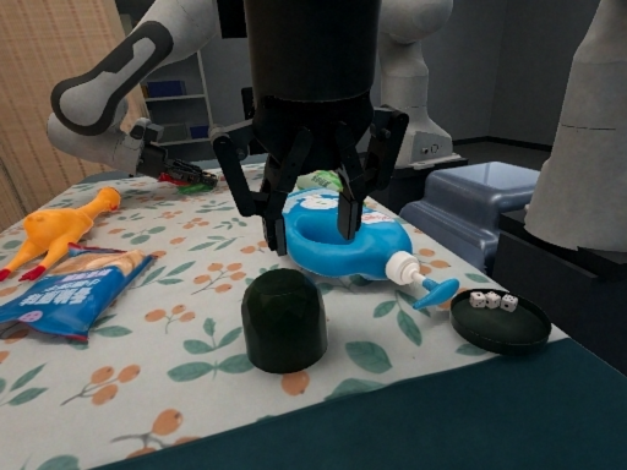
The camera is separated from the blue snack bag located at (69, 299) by 36.5cm.
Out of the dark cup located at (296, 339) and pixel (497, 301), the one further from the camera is pixel (497, 301).
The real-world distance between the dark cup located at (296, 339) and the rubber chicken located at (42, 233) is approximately 47.8cm.
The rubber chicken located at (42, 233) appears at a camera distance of 51.3cm.
